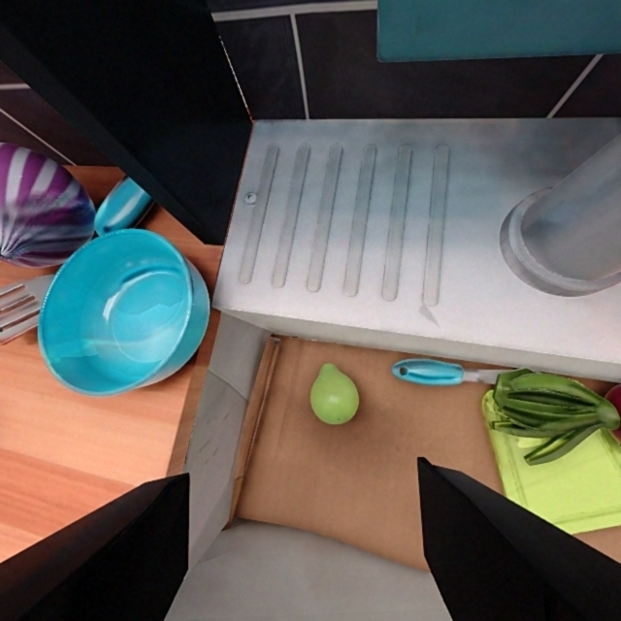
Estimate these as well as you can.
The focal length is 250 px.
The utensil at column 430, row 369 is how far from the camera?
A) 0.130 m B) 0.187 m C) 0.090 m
B) 0.187 m
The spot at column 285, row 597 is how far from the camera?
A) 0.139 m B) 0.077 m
A) 0.139 m
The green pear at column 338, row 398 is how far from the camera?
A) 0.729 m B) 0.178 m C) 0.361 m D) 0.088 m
B) 0.178 m
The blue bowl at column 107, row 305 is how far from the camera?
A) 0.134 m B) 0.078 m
A) 0.134 m
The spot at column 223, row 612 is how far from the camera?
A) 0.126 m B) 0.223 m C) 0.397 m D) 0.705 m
A) 0.126 m
